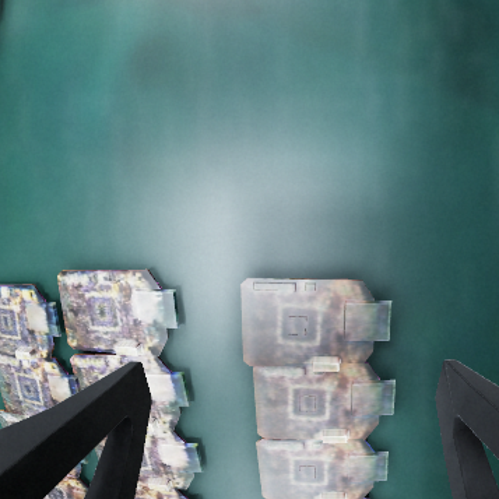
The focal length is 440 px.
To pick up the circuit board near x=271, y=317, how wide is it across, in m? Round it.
0.04 m
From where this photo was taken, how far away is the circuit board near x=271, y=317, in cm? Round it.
18 cm
